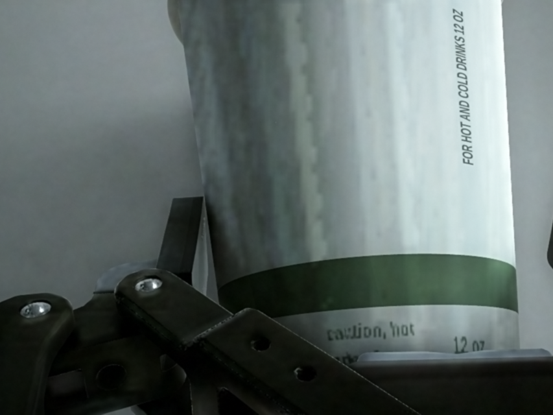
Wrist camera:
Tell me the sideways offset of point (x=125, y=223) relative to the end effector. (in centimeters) Left: 6.9 cm
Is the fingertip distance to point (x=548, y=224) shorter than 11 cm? Yes
